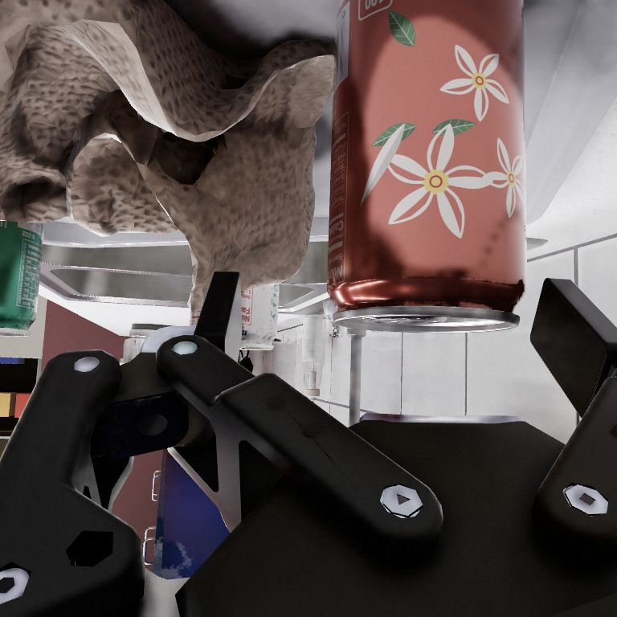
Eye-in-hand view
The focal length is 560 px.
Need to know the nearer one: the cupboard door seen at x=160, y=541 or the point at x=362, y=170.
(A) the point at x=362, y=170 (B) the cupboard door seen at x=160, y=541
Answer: (A) the point at x=362, y=170
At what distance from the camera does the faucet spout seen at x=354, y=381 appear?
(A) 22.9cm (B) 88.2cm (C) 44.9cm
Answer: (B) 88.2cm
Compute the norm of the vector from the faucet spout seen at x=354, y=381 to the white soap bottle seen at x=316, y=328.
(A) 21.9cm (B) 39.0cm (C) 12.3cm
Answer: (B) 39.0cm
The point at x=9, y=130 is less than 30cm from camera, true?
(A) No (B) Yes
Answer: (B) Yes
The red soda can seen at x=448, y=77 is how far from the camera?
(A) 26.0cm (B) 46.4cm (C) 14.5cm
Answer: (C) 14.5cm
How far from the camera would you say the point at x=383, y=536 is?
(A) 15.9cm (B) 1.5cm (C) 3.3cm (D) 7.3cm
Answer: (D) 7.3cm
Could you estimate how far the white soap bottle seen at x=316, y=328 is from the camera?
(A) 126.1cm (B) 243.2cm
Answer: (A) 126.1cm
